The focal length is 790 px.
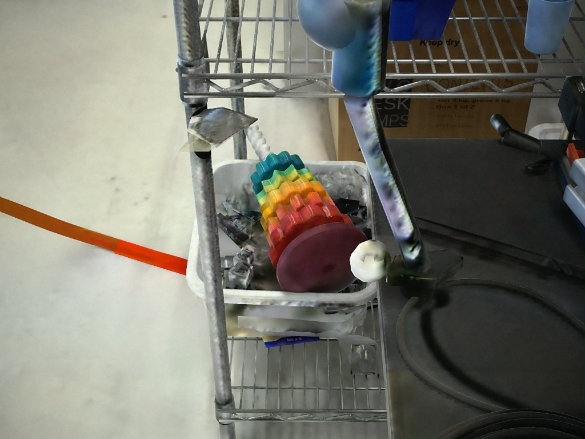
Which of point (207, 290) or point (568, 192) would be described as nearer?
point (568, 192)

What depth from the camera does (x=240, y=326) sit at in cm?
130.8

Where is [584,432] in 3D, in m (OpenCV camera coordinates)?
(0.165, 0.121, 0.449)

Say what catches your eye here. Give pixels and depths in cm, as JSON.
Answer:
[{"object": "light blue cup", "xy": [546, 35], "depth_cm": 87.6}]

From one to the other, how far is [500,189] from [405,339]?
185 mm

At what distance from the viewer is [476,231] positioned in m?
0.607

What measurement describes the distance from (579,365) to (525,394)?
4.6 centimetres

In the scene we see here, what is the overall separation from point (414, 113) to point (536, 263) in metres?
1.269

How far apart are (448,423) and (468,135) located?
4.754 feet

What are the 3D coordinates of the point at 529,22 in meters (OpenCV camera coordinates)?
(0.264, -0.219, 0.882)

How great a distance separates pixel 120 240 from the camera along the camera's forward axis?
173.8 cm

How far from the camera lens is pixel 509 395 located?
1.606 ft

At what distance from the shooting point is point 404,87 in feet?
2.844

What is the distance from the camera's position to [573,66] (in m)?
2.131

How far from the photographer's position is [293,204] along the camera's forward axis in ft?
4.104

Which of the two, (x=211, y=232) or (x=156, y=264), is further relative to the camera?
(x=156, y=264)

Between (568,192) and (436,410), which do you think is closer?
(436,410)

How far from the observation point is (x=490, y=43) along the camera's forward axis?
67.09 inches
